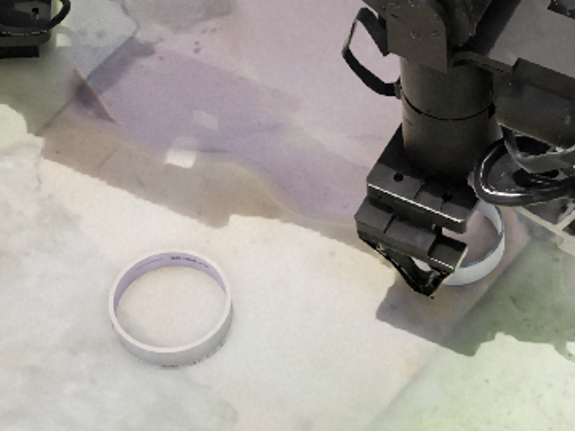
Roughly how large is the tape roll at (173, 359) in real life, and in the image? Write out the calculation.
True size ≈ 7.4 cm
Edges: (108, 306), (233, 306)
Size in pixels = 233 - 108 = 125 px
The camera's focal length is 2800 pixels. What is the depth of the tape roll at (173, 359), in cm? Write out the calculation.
Depth = focal length · true size / size in pixels = 2800 · 7.4 / 125 = 165.8 cm
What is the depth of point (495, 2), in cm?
149.8
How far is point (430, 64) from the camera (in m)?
1.481
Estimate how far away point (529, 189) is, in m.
1.553
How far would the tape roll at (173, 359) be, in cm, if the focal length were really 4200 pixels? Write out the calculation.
Depth = focal length · true size / size in pixels = 4200 · 7.4 / 125 = 248.6 cm
